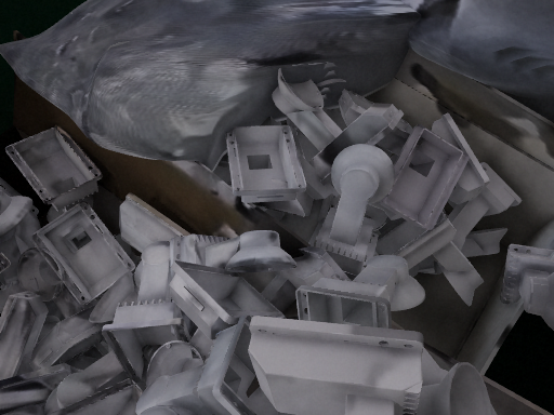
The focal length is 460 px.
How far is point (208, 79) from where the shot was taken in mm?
611

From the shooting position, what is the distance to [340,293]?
0.442 meters

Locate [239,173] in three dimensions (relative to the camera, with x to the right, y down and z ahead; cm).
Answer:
(-4.9, -4.5, 61.0)

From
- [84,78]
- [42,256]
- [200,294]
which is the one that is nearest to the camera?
[200,294]

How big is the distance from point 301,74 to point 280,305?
13.38 inches

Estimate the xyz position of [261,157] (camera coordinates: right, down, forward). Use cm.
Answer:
(-2.4, -7.6, 69.8)

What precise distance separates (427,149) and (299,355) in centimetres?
48.3

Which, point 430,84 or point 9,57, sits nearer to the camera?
point 9,57

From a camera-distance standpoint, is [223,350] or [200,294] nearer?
[223,350]

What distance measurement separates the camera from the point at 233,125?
2.184 feet

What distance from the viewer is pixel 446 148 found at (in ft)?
2.337

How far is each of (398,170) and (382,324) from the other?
12.14 inches

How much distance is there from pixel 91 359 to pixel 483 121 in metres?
0.749

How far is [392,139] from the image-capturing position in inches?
28.67

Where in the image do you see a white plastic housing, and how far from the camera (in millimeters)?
(135, 318), 546 millimeters

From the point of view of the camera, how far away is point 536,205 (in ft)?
2.721

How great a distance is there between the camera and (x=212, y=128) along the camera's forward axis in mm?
612

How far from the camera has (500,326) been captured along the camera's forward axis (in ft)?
2.272
